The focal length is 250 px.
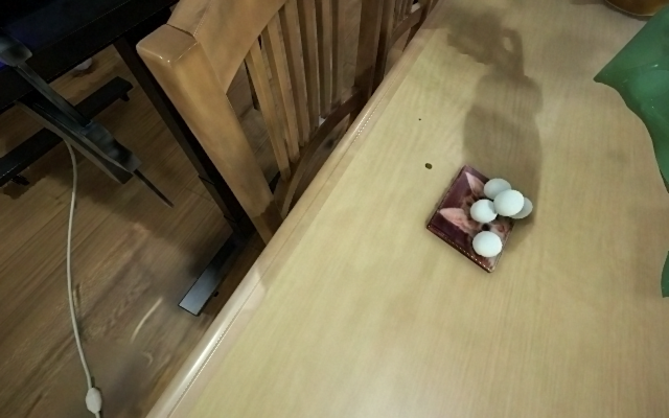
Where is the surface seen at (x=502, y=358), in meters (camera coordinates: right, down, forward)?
(0.145, 0.130, 0.221)

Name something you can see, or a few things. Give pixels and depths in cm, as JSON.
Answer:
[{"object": "chair", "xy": [186, 67], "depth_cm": 18.1}, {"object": "white ball", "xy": [487, 209], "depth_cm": 24.7}]

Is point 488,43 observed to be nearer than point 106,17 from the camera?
No

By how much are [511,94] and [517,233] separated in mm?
222

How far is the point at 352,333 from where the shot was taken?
21.3 centimetres

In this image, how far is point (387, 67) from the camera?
5.012 feet

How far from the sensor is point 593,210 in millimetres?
302

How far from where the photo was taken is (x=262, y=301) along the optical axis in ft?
0.701

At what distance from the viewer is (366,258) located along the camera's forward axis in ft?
0.789

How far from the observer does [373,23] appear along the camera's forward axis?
49.2 cm

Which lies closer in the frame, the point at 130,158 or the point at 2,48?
the point at 2,48

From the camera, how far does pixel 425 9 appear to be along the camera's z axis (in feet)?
2.743

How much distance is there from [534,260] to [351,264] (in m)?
0.193

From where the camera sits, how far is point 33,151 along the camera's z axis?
93.3cm

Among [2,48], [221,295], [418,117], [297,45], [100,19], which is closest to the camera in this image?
[2,48]

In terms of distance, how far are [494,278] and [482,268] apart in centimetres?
1.6

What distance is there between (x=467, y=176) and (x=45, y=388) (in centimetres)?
123.1

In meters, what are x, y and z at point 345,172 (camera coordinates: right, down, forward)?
(0.012, -0.039, 0.276)
